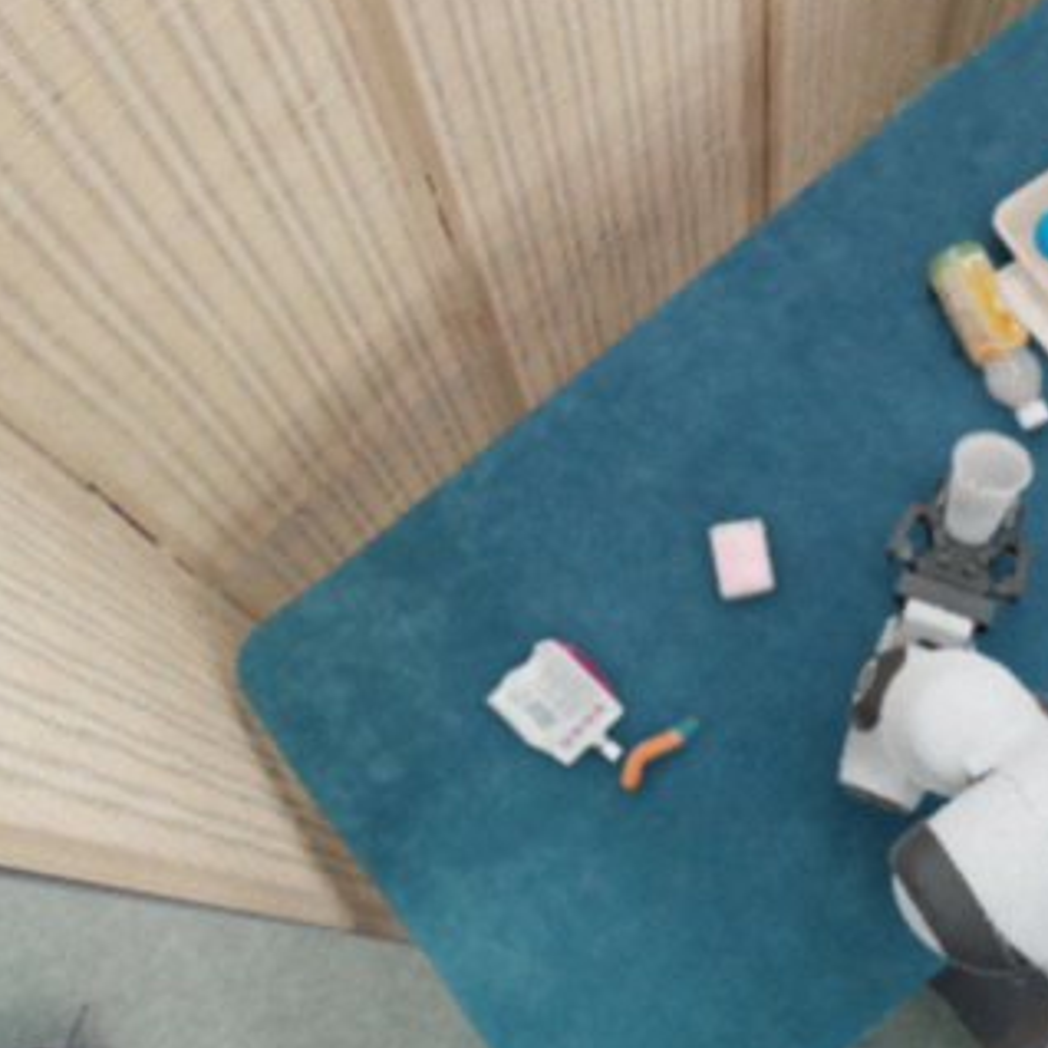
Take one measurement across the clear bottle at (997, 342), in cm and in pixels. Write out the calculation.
Actual size: about 18.7 cm
Endpoints: (949, 250), (1030, 404)
Size in the image = sqrt((1030 - 949)^2 + (404 - 250)^2) = 174 px
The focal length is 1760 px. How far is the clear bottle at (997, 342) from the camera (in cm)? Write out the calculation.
Distance = focal length * actual size / size in the image = 1760 * 18.7 / 174 = 189.1 cm
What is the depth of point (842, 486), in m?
1.900
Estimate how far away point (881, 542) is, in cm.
187.4
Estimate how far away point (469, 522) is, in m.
1.951
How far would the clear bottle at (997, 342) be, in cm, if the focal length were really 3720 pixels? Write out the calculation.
Distance = focal length * actual size / size in the image = 3720 * 18.7 / 174 = 399.8 cm
